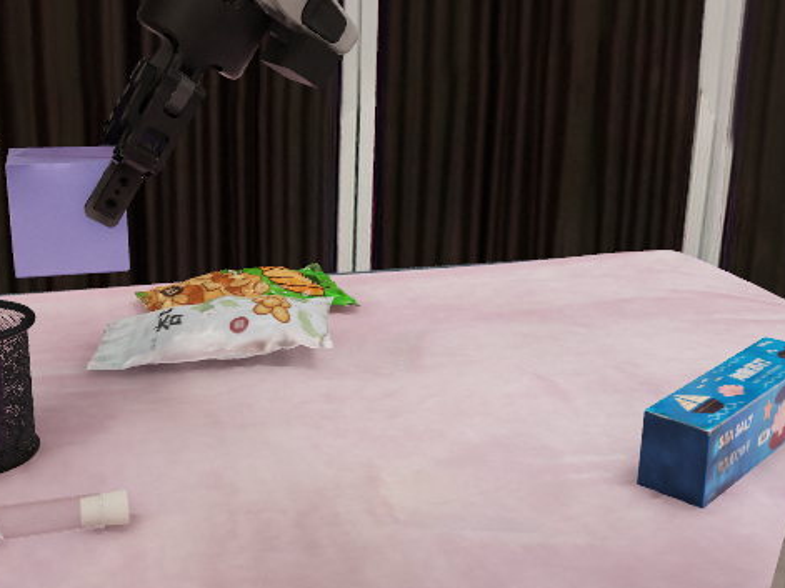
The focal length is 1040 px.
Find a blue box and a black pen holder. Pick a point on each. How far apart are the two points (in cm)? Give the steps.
Blue box: pixel (732, 427), depth ≈ 66.6 cm
Black pen holder: pixel (25, 440), depth ≈ 68.4 cm
Offset in the image plane ≈ 46.2 cm
Depth offset = 68.4 - 66.6 = 1.8 cm
Total distance = sqrt(offset in the image plane^2 + depth offset^2) = sqrt(46.2^2 + 1.8^2) = 46.2 cm
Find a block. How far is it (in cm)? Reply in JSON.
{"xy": [37, 234], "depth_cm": 63.8}
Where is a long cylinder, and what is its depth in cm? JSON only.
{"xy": [59, 515], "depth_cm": 58.9}
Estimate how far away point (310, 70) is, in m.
0.659
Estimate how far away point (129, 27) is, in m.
1.283
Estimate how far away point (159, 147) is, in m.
0.643
